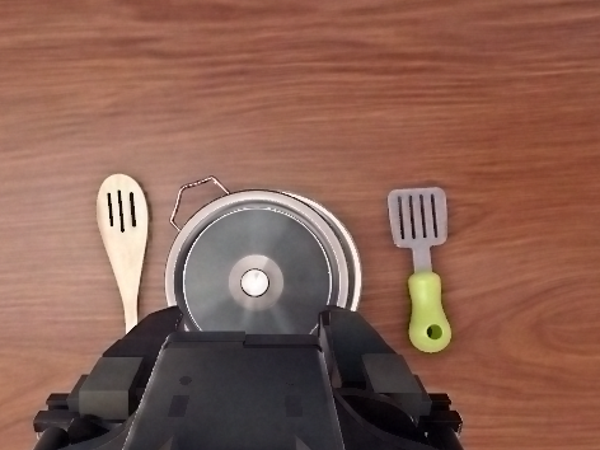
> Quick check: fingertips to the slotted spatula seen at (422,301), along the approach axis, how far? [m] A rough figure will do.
The fingertips would draw even with the slotted spatula after a forward move of 0.11 m.
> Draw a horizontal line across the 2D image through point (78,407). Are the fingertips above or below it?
In the 2D image, the fingertips are above point (78,407).
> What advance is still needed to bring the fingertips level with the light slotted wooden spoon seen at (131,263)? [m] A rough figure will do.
The forward distance from the fingertips along the gripper's pointing direction to the light slotted wooden spoon is 0.12 m.
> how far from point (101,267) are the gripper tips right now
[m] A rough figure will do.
The distance from the fingertips to point (101,267) is 0.16 m.
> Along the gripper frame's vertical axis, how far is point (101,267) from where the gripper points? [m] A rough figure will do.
The up/down move of the end effector in its own frame that lines it up with point (101,267) is 0.03 m down.
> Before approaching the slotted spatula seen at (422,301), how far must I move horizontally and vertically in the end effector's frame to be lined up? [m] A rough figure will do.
To line the gripper up with the slotted spatula seen at (422,301) in its own frame, it should move 0.10 m right and 0.04 m down.
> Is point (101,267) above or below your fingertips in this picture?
In the picture, point (101,267) is above the fingertips.
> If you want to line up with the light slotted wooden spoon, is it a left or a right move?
Compared with the jaws, the light slotted wooden spoon is off to the left.
